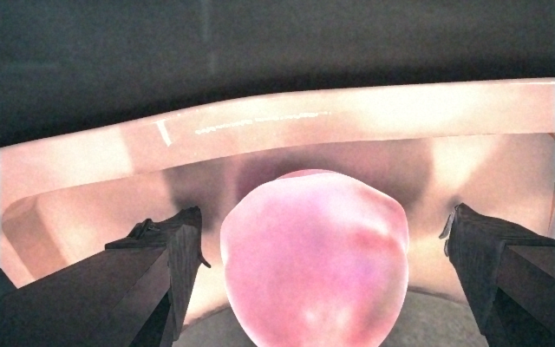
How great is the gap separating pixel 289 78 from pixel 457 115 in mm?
34

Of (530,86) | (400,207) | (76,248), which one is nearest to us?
(530,86)

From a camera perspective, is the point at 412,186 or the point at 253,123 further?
the point at 412,186

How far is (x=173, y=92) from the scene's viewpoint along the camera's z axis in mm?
129

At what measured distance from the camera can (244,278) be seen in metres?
0.12

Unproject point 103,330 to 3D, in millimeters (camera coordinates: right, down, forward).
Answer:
(-25, 23, 89)

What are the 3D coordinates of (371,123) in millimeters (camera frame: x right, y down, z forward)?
(18, -10, 119)

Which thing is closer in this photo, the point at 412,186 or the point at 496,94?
the point at 496,94

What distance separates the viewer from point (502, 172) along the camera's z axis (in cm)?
14.6

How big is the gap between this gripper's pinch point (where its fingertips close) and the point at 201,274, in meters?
0.04

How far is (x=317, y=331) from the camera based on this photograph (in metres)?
0.12

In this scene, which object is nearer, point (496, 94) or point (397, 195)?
point (496, 94)

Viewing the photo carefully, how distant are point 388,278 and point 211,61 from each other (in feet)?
0.18

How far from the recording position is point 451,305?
0.18 meters

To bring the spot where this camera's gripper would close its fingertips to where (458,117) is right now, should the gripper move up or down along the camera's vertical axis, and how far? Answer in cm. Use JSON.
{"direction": "up", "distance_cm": 2.3}

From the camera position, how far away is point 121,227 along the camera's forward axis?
156 mm

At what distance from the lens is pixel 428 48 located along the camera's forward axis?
0.398 ft

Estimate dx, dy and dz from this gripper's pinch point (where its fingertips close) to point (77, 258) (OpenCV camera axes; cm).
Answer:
(-6.5, 1.1, 1.3)

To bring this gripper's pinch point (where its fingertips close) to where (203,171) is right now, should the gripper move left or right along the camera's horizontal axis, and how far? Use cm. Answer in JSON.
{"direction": "left", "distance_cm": 2.9}

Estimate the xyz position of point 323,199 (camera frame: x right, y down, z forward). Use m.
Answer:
(0.009, 0.005, 0.125)

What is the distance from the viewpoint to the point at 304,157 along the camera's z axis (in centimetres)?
13.9

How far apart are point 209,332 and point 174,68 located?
8.7cm

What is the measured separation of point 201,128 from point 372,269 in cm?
4.3

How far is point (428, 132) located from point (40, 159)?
78 millimetres

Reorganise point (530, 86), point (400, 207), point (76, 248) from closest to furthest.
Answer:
1. point (530, 86)
2. point (400, 207)
3. point (76, 248)

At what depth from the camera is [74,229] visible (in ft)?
0.52
